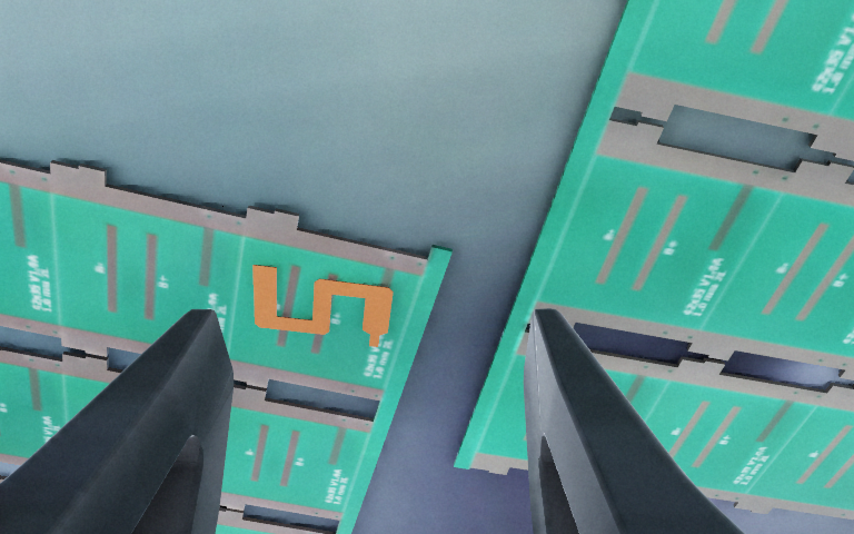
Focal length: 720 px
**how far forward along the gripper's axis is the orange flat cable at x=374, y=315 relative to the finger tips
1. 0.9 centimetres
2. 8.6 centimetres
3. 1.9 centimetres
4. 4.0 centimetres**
4.

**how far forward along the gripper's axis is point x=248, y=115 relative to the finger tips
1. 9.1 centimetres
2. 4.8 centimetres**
2.

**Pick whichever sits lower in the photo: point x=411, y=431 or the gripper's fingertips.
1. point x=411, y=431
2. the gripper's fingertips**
1.

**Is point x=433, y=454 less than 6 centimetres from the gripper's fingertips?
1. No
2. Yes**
1.

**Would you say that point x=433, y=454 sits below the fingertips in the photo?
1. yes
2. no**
1.

